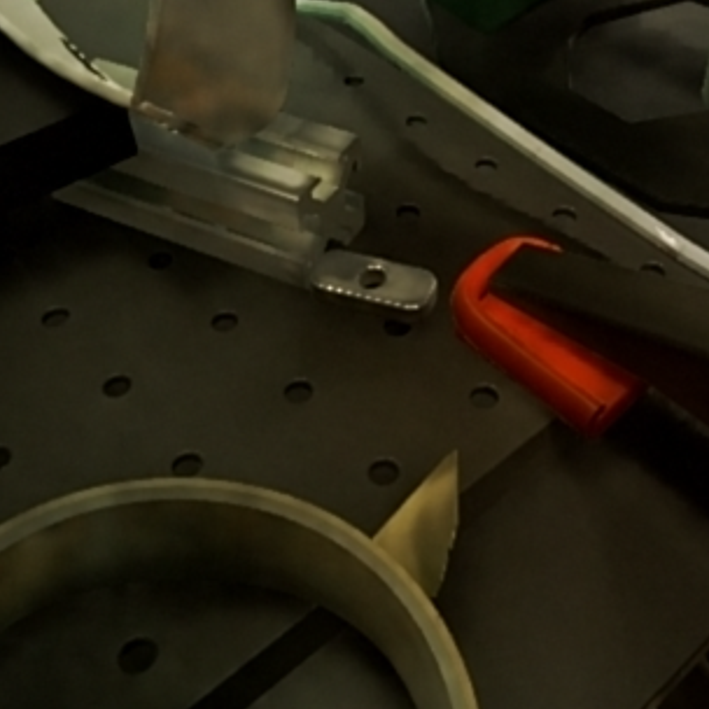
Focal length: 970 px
**Question:** What's the range from the camera to the small metal plate at (344, 281) in cm? Leave out the unit.
**Answer:** 20.1

**Question:** So how far away from us is the beige tape roll at (292, 546) in this picture in cm? Leave out the unit.
**Answer:** 14.5

**Question:** Is it the surface at (495, 355) or the surface at (486, 73) that's farther from the camera?
**Answer:** surface at (486, 73)

**Question:** Depth order question: does the surface at (313, 344) come after the surface at (672, 206) going away from the camera? Return a boolean.
**Answer:** False

**Question:** Say whether the surface at (332, 351) is located less than 30 centimeters from the camera that shot this. Return a boolean.
**Answer:** True

**Question:** Estimate the distance that separates the beige tape roll at (292, 546) and the small metal plate at (344, 281). (Unit: cm) Leave out the unit.
**Answer:** 7.1

**Question:** Estimate the camera's range to the surface at (66, 516). (Unit: cm) Leave out the unit.
**Answer:** 13.7

**Question:** What's the distance from my viewpoint to the surface at (432, 570) in cm? Leave out the unit.
**Answer:** 15.0

